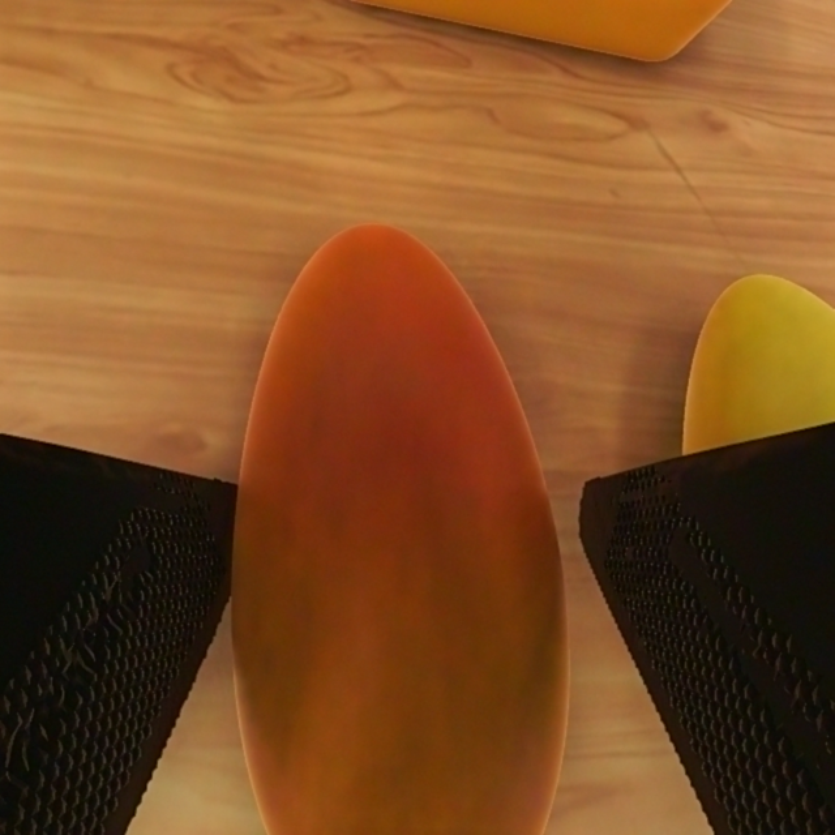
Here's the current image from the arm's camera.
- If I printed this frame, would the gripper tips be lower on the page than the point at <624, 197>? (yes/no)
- Yes.
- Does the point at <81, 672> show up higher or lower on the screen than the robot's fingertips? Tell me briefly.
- In the photo, the point at <81, 672> appears lower than the robot's fingertips.
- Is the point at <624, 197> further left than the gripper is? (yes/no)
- no
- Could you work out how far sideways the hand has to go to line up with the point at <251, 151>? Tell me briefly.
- About 4.1cm to the left.
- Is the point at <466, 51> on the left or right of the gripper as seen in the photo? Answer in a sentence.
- The answer is right.
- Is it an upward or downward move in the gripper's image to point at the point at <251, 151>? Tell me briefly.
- Up.
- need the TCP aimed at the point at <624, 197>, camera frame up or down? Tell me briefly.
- Up, as the camera sees it.
